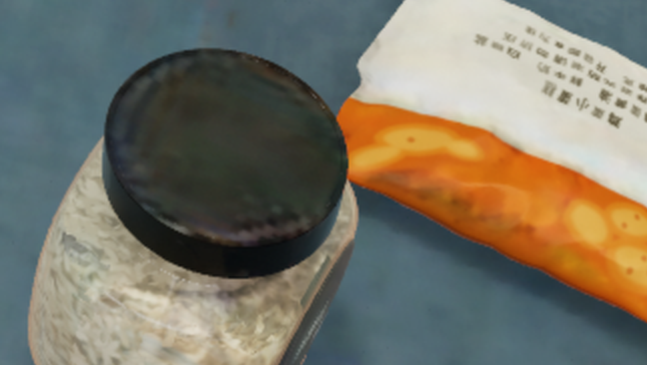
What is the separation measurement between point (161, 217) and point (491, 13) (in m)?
0.214

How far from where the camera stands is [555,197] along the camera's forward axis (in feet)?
2.142

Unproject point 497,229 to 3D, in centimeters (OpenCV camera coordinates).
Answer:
(5.3, 1.4, 64.9)

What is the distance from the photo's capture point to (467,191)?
25.63 inches

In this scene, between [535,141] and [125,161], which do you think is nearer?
[125,161]

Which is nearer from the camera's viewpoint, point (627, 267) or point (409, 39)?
point (627, 267)

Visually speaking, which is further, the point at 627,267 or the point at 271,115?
the point at 627,267

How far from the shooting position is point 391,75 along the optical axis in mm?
683

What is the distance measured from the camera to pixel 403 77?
68.0cm

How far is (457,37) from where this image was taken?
690 millimetres

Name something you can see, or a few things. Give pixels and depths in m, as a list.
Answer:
- white orange packet [481,109]: 0.668 m
- jar [107,349]: 0.541 m

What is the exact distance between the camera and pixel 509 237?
2.128 feet

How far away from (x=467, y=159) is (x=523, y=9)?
0.249 ft

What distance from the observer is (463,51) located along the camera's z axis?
685 mm

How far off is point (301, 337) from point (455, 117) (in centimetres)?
12.8

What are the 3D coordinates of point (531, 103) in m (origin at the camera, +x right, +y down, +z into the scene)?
(0.066, -0.025, 0.672)

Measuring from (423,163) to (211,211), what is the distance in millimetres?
143

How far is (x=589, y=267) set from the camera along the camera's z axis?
647 millimetres
